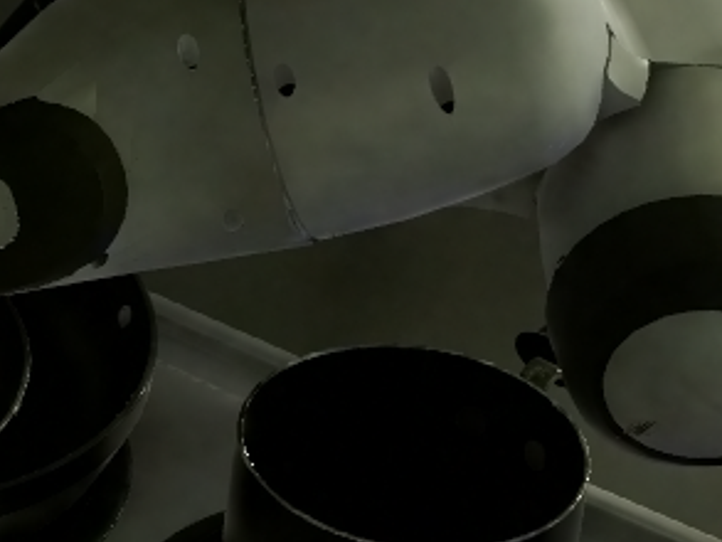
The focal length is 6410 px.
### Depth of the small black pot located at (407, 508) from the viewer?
2.66 m

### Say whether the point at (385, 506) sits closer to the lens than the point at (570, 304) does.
No

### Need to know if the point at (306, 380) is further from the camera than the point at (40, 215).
Yes

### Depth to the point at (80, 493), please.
2.62 m

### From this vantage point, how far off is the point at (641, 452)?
2.16 m

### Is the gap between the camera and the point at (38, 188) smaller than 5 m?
Yes

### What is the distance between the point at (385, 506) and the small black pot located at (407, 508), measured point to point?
0.01 m

